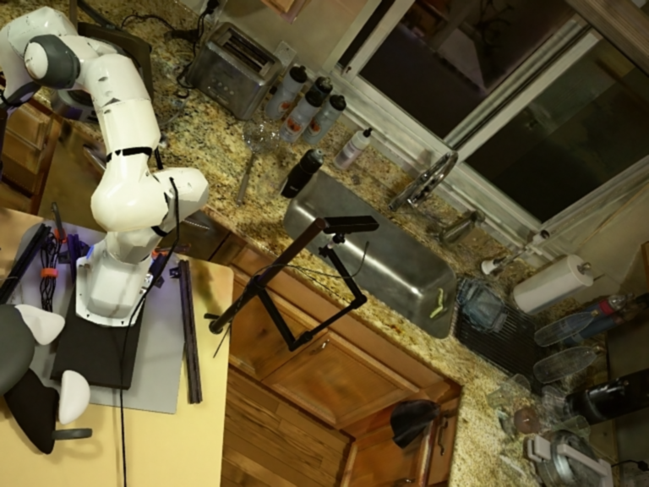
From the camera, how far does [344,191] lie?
2.086 meters

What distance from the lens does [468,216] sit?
209.6 centimetres

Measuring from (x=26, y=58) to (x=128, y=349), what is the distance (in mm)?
666

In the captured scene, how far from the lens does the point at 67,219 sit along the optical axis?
193.2 centimetres

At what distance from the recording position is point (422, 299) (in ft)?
7.460

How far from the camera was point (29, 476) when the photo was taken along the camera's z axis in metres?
1.089

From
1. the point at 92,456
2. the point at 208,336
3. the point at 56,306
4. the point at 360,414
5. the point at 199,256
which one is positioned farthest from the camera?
the point at 360,414

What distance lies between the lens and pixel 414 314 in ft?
7.314

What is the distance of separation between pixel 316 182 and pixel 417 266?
55.3 cm

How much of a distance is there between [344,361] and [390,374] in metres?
0.181

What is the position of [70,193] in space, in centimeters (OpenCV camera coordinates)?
(-86.3, -17.1, 182.4)

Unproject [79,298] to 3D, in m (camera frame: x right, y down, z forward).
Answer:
(-0.581, 0.131, 1.273)

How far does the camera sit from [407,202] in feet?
6.777

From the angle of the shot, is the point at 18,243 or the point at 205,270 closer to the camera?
the point at 18,243

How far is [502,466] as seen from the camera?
5.715 feet

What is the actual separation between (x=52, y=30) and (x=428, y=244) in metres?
1.481

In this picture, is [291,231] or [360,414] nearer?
[291,231]

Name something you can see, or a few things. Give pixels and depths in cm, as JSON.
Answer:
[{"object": "black drying mat", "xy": [499, 347], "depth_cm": 201.0}, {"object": "drawer", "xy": [23, 147], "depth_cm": 168.7}, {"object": "sink door", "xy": [324, 363], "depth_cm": 209.2}, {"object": "silver toaster", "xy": [220, 70], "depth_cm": 178.5}]
